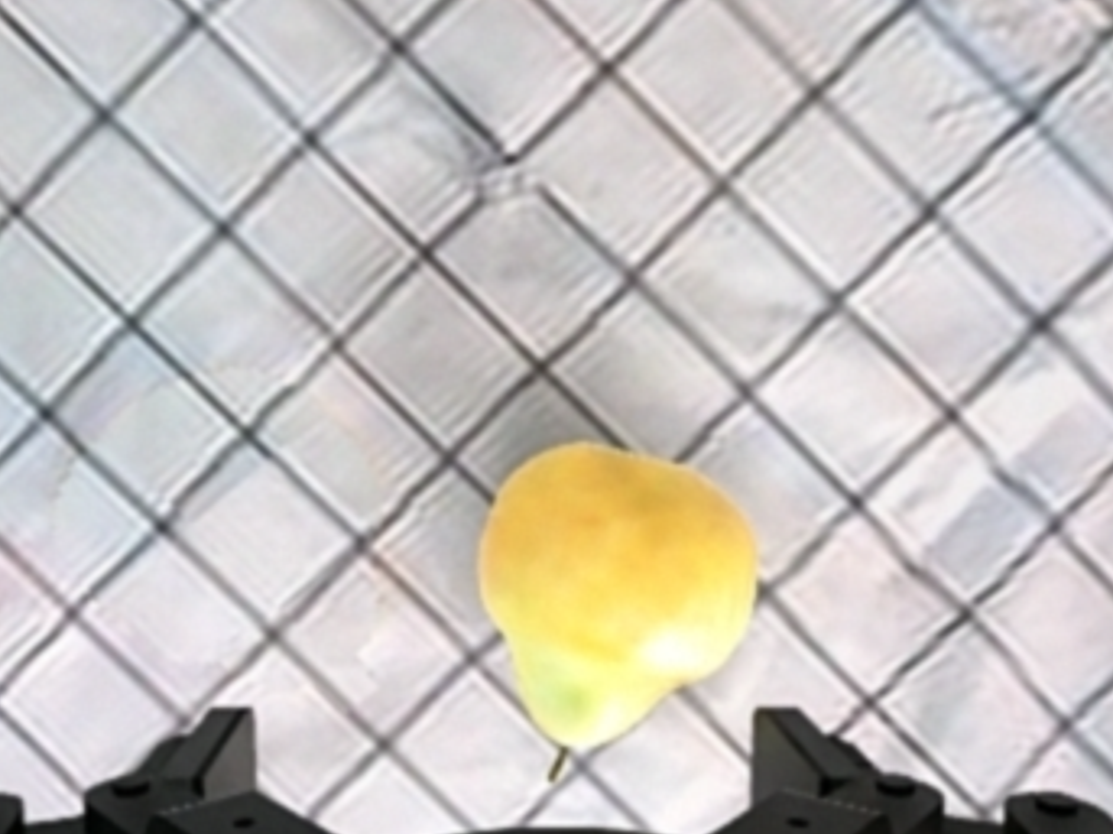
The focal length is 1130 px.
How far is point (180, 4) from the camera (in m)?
0.331
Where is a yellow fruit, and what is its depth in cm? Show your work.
Position in the image: (644, 556)
Edge pixels: (503, 633), (755, 539)
Size in pixels = √((755 - 503)² + (633 - 539)²) = 269 px
Physical size ≈ 6.9 cm
Depth = focal length · physical size / size in pixels = 1130 · 6.9 / 269 = 29.0 cm
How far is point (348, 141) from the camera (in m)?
0.334
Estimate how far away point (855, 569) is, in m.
0.345
